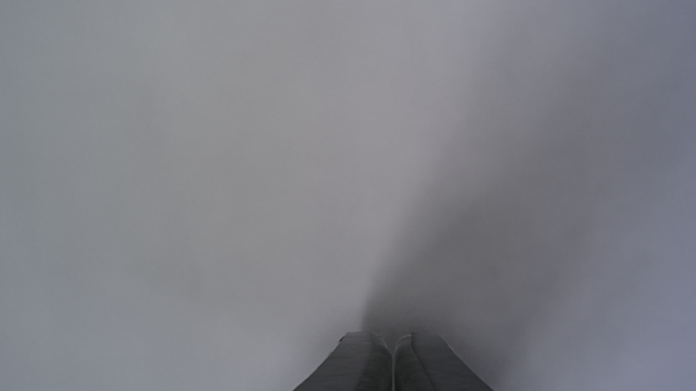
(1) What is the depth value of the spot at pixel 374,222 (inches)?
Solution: 4.8
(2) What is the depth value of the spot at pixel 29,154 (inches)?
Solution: 4.9
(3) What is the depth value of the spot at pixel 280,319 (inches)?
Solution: 4.9
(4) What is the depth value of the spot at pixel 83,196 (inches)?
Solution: 4.9
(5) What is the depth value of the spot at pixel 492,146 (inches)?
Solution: 4.7
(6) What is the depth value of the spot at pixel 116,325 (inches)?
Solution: 5.0
